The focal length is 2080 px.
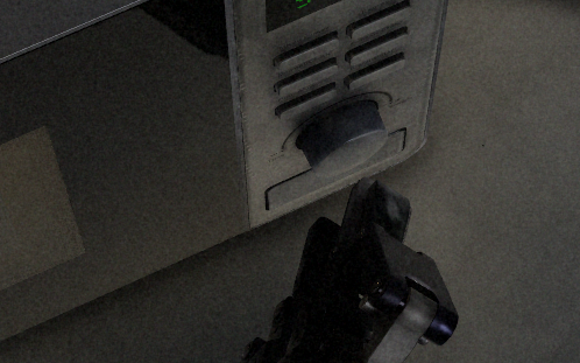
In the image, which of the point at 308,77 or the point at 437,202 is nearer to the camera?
the point at 308,77

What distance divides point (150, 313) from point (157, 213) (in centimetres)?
8.2

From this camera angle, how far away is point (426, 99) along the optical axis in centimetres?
78.7

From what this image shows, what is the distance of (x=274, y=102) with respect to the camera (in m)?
0.72

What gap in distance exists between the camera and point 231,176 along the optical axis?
2.510ft

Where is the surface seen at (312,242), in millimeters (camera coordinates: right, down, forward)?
(8, 21, 725)

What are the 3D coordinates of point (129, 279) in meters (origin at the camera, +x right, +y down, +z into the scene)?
(-0.063, 0.038, 0.818)

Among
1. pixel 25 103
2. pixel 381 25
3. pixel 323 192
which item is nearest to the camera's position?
pixel 25 103

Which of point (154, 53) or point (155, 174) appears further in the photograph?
point (155, 174)

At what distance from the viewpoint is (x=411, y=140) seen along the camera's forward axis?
2.696 feet

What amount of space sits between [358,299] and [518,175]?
0.611ft

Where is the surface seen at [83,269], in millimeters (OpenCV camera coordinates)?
(-78, 33, 782)

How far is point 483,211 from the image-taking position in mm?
848

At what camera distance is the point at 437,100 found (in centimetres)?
86.5

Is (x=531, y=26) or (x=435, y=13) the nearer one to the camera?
(x=435, y=13)

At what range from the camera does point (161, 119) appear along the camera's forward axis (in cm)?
68.6

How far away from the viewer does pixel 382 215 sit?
0.70m

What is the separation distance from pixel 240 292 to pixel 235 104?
0.15m

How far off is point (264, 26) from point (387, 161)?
0.611 feet

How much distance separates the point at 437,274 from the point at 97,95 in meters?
0.12

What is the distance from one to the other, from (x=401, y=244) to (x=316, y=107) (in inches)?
3.70

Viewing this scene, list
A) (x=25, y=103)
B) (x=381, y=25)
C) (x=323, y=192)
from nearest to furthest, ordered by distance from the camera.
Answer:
(x=25, y=103) → (x=381, y=25) → (x=323, y=192)

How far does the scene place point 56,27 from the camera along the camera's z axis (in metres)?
0.60
